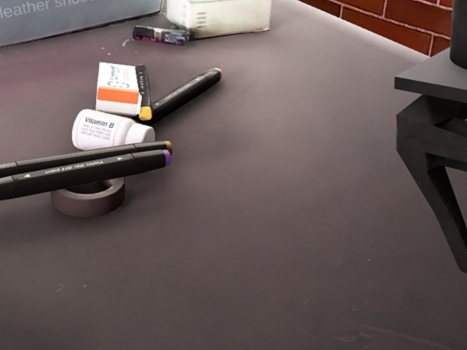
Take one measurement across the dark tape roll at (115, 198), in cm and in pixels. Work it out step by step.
True size: about 5.2 cm
Edges: (54, 207), (124, 193)
Size in pixels = sqrt((124 - 54)^2 + (207 - 193)^2) = 71 px
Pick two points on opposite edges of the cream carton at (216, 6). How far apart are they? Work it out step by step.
True size: about 12.5 cm
Edges: (166, 12), (271, 1)
Size in pixels = sqrt((271 - 166)^2 + (12 - 1)^2) = 106 px
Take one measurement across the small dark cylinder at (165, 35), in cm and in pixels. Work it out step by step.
True size: about 5.9 cm
Edges: (133, 32), (185, 38)
Size in pixels = sqrt((185 - 133)^2 + (38 - 32)^2) = 52 px
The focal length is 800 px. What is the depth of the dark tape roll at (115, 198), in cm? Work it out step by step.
Depth = focal length * true size / size in pixels = 800 * 5.2 / 71 = 58.6 cm
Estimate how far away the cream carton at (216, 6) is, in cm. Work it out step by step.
Depth = focal length * true size / size in pixels = 800 * 12.5 / 106 = 94.3 cm
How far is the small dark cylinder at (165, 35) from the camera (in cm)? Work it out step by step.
Depth = focal length * true size / size in pixels = 800 * 5.9 / 52 = 90.8 cm
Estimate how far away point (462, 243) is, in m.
0.38
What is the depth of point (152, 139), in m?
0.66
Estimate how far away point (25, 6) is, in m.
0.84
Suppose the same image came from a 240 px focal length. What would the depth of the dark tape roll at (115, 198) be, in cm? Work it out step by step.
Depth = focal length * true size / size in pixels = 240 * 5.2 / 71 = 17.6 cm
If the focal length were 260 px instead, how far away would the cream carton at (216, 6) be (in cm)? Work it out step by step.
Depth = focal length * true size / size in pixels = 260 * 12.5 / 106 = 30.7 cm
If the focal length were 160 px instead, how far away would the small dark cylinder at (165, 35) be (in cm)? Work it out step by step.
Depth = focal length * true size / size in pixels = 160 * 5.9 / 52 = 18.2 cm
